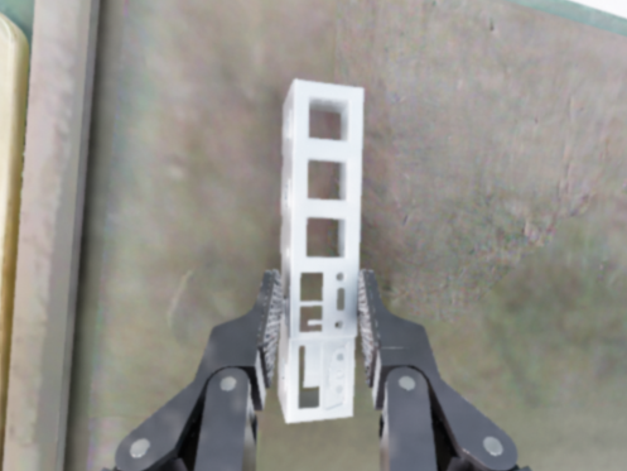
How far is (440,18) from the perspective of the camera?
0.193 meters

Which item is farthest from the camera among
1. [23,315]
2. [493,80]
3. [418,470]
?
[493,80]

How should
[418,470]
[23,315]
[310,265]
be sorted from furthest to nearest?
[23,315] > [310,265] > [418,470]

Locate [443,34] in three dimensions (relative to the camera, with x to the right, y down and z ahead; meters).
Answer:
(0.068, -0.104, 0.193)

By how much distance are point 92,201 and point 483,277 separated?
0.200 m

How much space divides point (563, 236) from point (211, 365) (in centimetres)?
21.0

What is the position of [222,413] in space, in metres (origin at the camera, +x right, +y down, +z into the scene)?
(-0.021, 0.041, 0.083)

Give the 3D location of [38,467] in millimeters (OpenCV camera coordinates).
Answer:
(-117, 99, 155)

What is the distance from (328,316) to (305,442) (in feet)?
0.316

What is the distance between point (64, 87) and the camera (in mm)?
154

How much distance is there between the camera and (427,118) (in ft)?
0.633

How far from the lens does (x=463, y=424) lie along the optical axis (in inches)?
3.12

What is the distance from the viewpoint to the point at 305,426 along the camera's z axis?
0.611ft

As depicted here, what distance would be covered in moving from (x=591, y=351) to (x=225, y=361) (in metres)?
0.230

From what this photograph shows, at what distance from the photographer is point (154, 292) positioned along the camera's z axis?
17.2 cm

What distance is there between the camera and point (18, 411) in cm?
15.4

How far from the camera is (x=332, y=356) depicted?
13.5 centimetres

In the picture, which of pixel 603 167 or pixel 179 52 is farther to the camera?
pixel 603 167

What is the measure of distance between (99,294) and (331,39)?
0.162 m

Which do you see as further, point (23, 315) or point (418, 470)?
point (23, 315)

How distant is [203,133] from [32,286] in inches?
3.78

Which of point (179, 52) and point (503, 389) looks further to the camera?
point (503, 389)

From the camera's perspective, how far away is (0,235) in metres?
0.154
